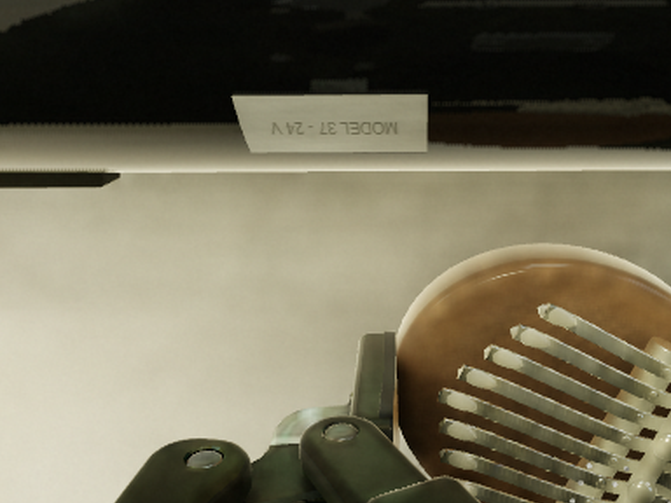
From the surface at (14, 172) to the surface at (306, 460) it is 8.3 cm.
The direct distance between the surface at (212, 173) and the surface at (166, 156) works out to 6.5 cm.
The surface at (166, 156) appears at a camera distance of 14.5 cm.
